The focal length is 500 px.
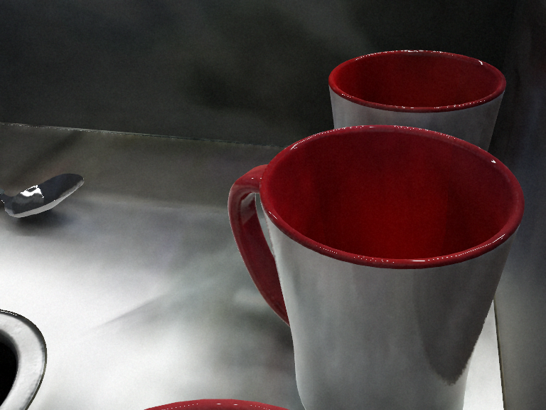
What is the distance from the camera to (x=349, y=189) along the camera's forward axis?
0.728 feet

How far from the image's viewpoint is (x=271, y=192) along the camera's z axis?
184 millimetres

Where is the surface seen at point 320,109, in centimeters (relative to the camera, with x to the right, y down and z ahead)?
(3.9, -7.9, 41.0)

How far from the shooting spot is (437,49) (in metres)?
0.359

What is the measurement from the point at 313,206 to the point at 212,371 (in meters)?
0.104

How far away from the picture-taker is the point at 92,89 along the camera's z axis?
0.465 m

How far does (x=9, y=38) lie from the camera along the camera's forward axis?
46.0 centimetres

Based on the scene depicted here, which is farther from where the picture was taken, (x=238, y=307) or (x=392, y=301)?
(x=238, y=307)

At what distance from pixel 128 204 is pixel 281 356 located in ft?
0.628

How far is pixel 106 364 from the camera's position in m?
0.266

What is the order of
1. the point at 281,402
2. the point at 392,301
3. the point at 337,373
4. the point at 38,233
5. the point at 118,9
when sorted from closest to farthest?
the point at 392,301
the point at 337,373
the point at 281,402
the point at 38,233
the point at 118,9

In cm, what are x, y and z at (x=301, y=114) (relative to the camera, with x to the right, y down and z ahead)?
(2.4, -7.6, 41.8)

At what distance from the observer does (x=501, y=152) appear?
31.4 cm

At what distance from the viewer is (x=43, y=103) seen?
491mm

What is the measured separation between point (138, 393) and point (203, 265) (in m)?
0.096

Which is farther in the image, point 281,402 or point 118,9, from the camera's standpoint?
point 118,9

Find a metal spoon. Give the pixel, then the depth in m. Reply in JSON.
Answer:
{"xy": [30, 197], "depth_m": 0.402}

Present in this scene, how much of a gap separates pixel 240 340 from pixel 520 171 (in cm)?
17.1
